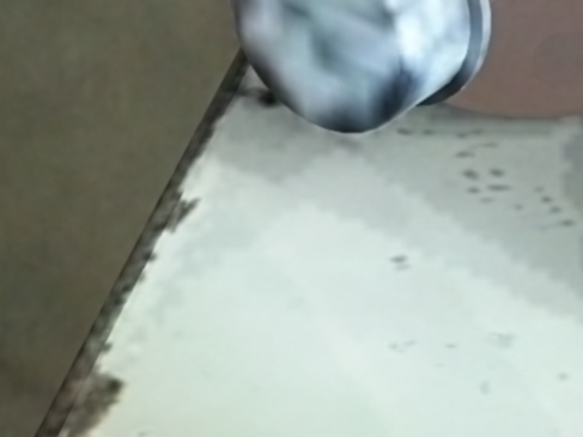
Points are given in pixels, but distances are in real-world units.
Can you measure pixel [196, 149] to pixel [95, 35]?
Roughly 35.6cm

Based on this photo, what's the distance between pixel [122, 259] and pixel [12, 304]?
Roughly 2.7cm

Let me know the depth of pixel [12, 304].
Roughly 74.2cm

